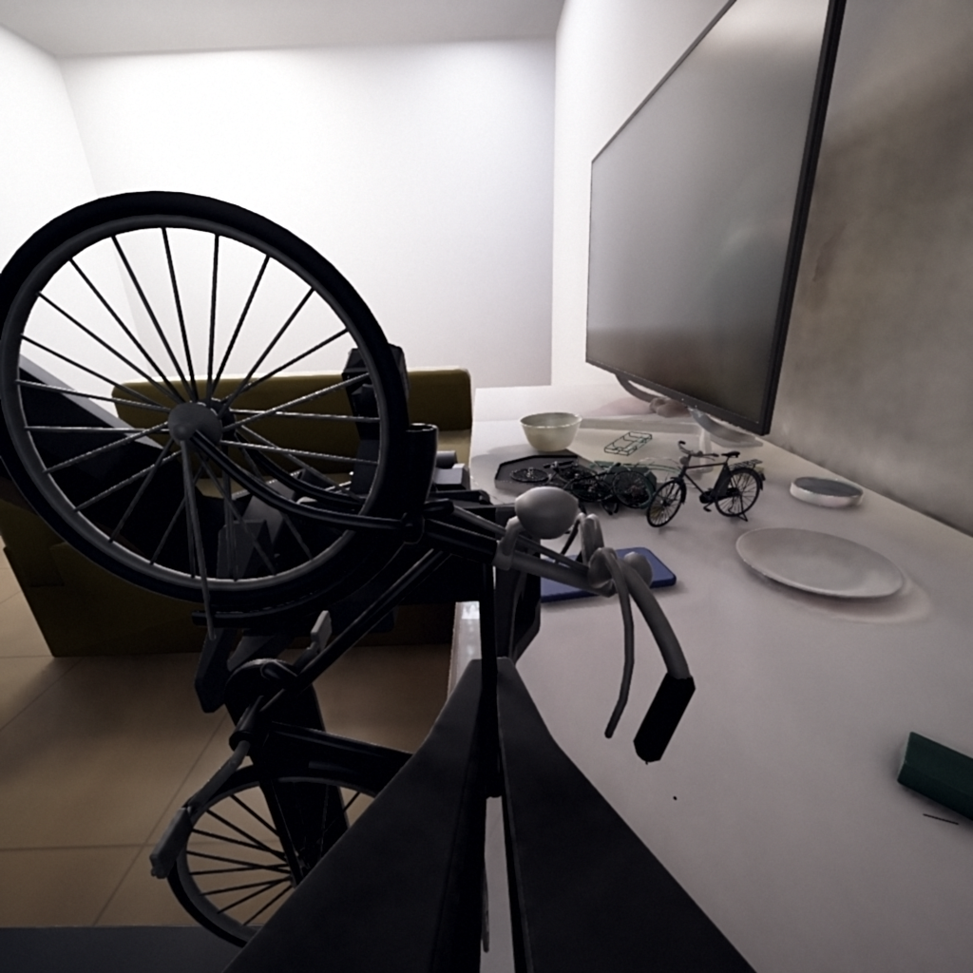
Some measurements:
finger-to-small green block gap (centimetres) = 33.3
